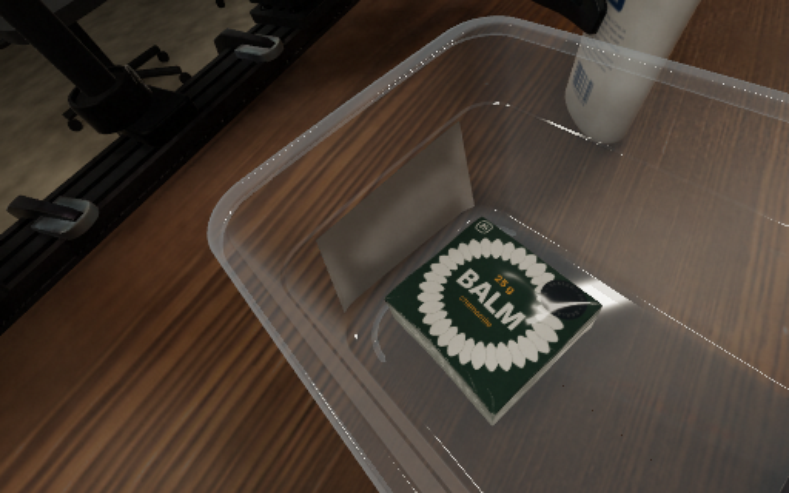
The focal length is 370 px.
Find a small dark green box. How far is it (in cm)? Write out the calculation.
Pixel: (513, 333)
Opposite edges: (436, 254), (549, 368)
Apparent size = √((549 - 436)² + (368 - 254)²) = 161 px
Actual size ≈ 6.5 cm
Distance from the camera = focal length × actual size / apparent size = 370 × 6.5 / 161 = 14.9 cm
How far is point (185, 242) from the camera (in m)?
0.25
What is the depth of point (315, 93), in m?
0.31
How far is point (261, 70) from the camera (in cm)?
32.2
